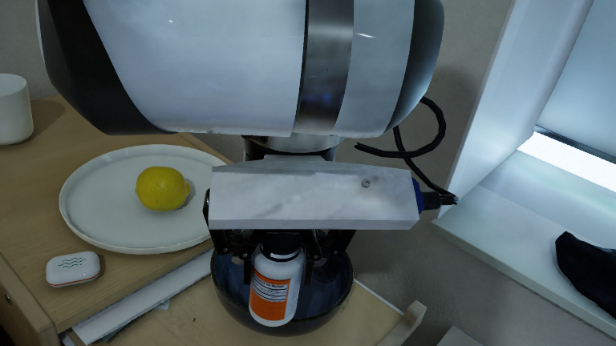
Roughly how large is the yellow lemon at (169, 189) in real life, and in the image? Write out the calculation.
Actual size ≈ 8.0 cm
Endpoints: (134, 189), (190, 189)
Size in the image = 190 − 134 = 56 px
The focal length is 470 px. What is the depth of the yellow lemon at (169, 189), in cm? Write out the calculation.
Depth = focal length × actual size ÷ size in the image = 470 × 8.0 ÷ 56 = 67.1 cm
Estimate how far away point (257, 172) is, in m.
0.30
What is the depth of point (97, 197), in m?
0.70
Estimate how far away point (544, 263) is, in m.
0.66
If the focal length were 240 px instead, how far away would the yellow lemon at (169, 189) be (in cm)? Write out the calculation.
Depth = focal length × actual size ÷ size in the image = 240 × 8.0 ÷ 56 = 34.3 cm
